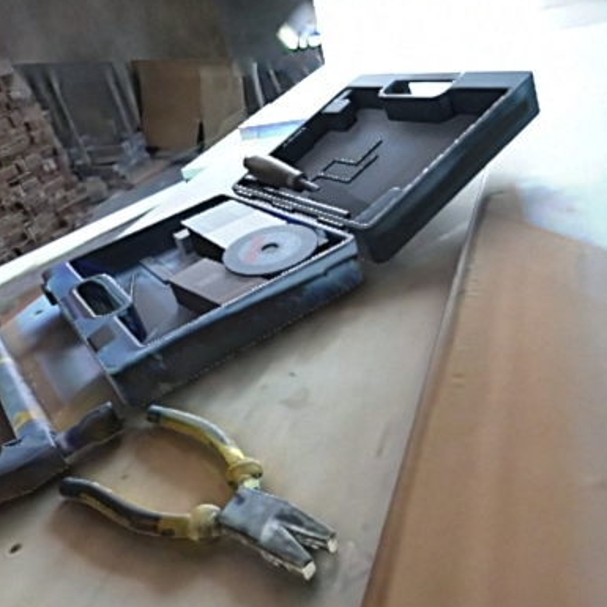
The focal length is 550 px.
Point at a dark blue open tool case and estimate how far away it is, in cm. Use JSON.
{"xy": [382, 148], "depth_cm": 60.3}
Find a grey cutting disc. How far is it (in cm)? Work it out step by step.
Position in the image: (298, 251)
Edge pixels: (223, 262), (318, 239)
Size in the image = √((318 − 223)² + (262 − 239)²) = 98 px
Real size ≈ 8.7 cm
Depth = focal length × real size / size in the image = 550 × 8.7 / 98 = 48.8 cm
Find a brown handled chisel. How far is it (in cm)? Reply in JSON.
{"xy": [267, 172], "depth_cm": 59.9}
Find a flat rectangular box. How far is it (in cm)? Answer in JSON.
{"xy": [243, 218], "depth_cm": 56.7}
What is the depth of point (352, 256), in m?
0.463
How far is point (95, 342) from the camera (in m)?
0.420
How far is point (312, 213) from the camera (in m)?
0.524
